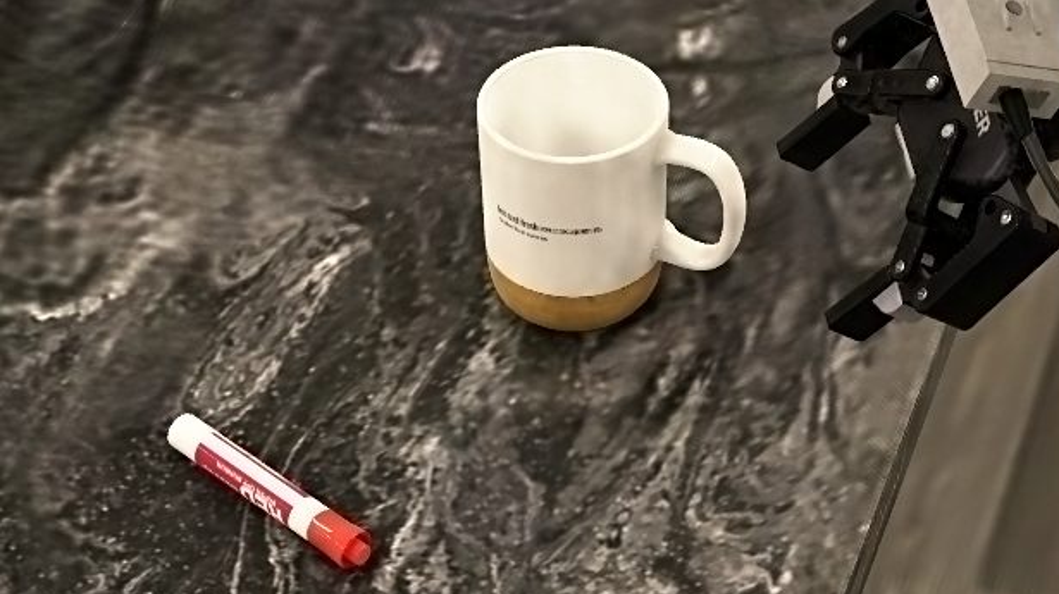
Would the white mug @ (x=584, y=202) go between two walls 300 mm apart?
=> Yes
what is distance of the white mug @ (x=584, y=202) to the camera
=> Roughly 1169 mm
